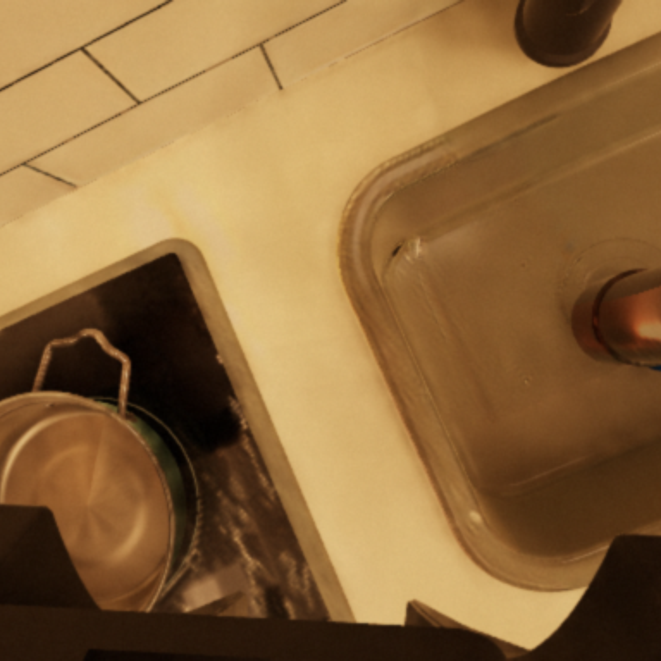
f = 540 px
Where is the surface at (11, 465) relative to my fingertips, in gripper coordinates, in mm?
137 millimeters to the left / 13 millimeters down / 78 millimeters forward
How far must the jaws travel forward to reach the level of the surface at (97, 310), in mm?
105 millimeters
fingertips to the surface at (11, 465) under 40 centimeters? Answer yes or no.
yes
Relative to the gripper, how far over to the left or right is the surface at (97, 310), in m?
0.10 meters to the left
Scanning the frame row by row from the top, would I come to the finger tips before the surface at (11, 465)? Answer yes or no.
no
